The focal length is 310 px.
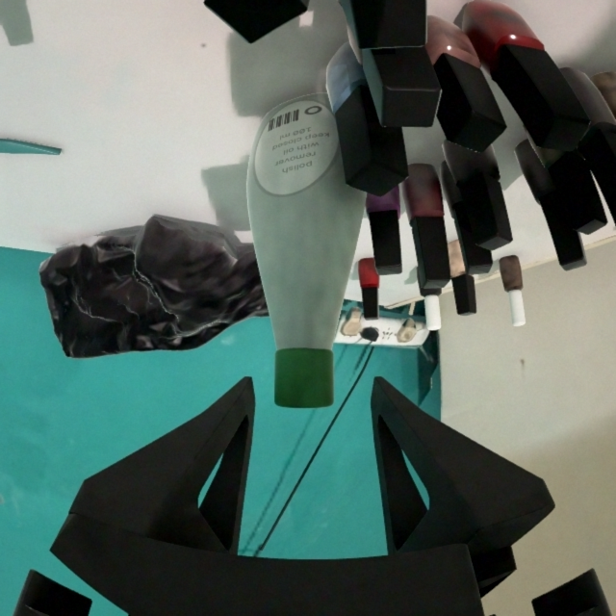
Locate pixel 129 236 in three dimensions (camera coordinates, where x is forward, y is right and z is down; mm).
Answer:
(248, -166, -67)

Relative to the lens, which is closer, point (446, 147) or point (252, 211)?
point (252, 211)

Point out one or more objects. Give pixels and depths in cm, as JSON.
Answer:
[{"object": "black plastic bag", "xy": [91, 309], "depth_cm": 27.2}, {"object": "pale green bottle", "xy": [293, 203], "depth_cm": 11.9}]

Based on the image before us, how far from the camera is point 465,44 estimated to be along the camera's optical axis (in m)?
0.08

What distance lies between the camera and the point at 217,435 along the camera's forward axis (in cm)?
7.0

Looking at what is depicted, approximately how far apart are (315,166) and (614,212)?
0.14 m

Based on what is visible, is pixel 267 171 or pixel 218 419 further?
pixel 267 171

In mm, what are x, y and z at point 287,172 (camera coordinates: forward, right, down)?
(123, -9, -58)

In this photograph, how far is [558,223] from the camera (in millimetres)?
131

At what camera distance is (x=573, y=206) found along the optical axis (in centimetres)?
10.8

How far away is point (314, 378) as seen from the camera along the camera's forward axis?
4.18 inches

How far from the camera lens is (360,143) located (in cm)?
9.2

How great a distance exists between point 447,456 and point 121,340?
0.31 m

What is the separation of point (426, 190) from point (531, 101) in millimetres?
118

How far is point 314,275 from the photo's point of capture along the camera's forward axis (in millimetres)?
112

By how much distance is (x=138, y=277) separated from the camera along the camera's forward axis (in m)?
0.27

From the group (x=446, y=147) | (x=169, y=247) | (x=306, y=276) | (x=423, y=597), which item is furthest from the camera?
(x=169, y=247)

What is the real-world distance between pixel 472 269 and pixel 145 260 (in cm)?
22.7
